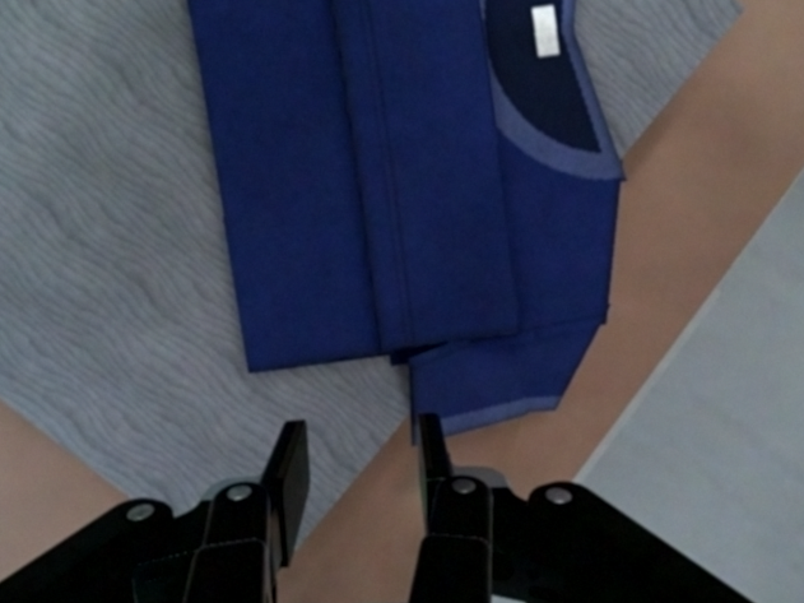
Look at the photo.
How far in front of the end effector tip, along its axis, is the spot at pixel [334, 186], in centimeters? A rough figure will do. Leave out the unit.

15

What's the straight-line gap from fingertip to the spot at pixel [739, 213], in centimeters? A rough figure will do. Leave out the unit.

37

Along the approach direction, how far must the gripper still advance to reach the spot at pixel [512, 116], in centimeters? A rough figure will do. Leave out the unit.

17

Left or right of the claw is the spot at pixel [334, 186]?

left

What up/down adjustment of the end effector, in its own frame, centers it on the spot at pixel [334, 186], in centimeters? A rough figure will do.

up by 7

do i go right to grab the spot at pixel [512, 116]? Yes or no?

yes

